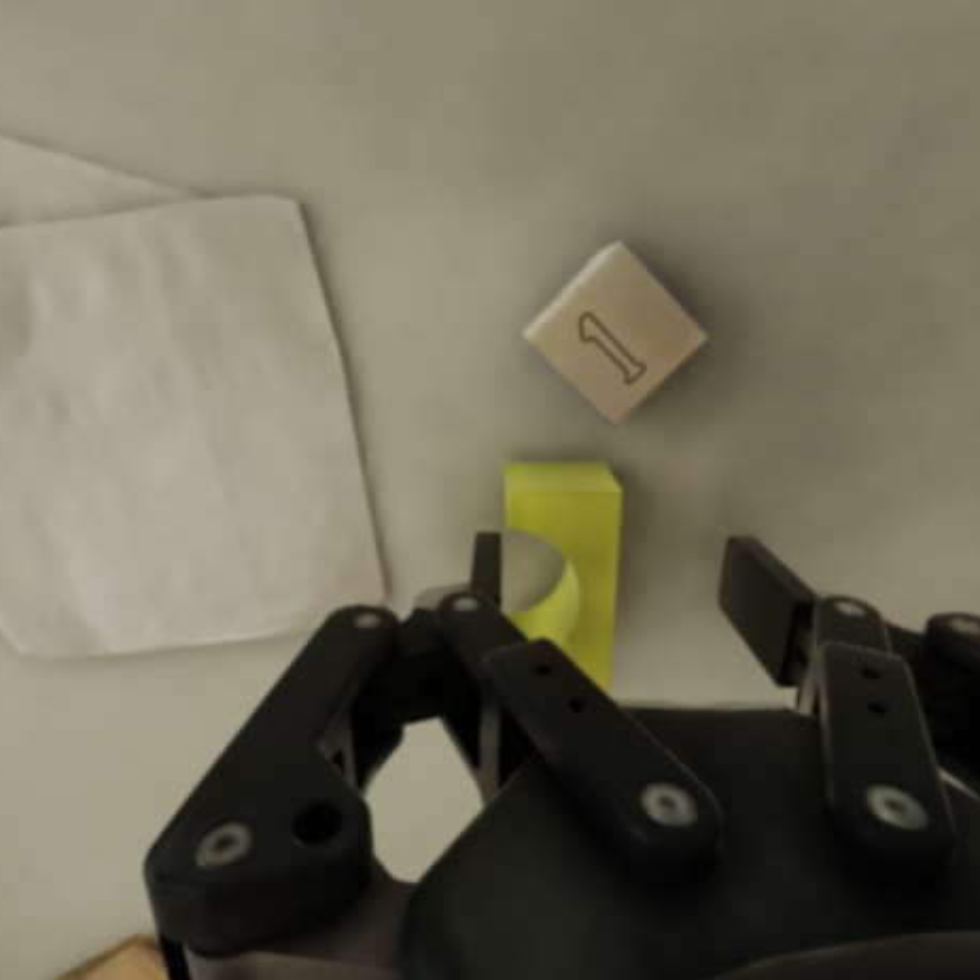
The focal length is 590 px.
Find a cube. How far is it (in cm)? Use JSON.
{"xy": [601, 308], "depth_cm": 13.3}
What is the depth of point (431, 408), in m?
0.170
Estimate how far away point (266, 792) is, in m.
0.072
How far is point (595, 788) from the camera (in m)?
0.069
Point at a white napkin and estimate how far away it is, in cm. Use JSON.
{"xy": [158, 399], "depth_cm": 16.4}
